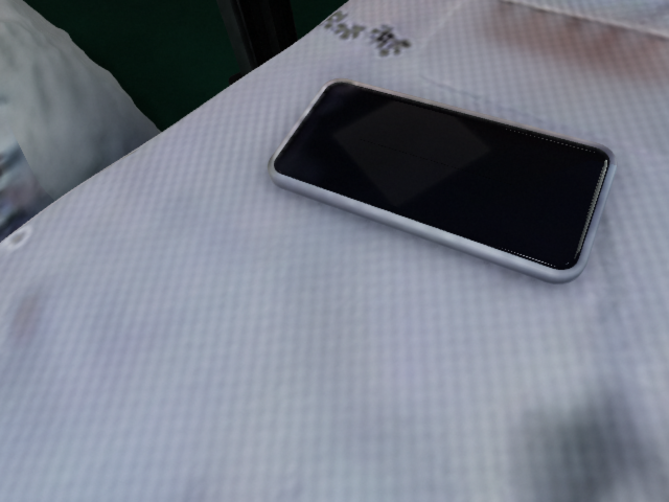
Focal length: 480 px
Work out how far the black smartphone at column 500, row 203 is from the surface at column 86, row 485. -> Around 21.0cm.
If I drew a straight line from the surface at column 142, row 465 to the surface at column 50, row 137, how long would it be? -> Around 89.0cm.
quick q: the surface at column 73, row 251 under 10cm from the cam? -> No.
